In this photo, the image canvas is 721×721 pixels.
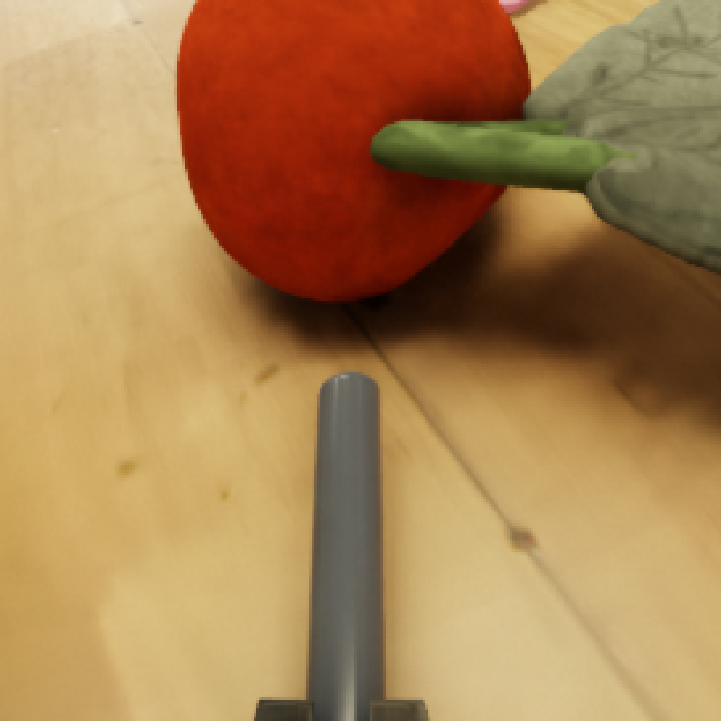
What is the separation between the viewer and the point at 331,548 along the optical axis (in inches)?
3.80

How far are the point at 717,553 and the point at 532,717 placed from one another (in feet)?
0.154

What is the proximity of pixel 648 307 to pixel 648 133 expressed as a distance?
0.059 m

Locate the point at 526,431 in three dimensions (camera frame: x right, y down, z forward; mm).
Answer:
(34, 15, 134)

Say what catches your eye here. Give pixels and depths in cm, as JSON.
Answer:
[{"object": "radish", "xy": [331, 162], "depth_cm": 11.4}]

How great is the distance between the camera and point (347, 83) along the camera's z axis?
0.106 m

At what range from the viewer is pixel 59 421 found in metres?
0.143

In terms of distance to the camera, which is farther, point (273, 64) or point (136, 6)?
point (136, 6)

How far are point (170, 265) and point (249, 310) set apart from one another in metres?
0.030

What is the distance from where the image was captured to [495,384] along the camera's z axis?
14.2 cm

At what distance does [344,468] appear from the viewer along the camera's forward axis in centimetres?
10.4

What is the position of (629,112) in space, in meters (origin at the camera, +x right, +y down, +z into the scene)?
(0.048, -0.043, 0.106)

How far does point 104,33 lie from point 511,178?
27.7 centimetres

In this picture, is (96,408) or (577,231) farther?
(577,231)

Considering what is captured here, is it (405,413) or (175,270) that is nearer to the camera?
(405,413)

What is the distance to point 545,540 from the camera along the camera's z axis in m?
0.119

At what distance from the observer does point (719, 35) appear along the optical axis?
0.424 ft

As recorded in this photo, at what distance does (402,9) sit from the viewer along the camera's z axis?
10.2 centimetres
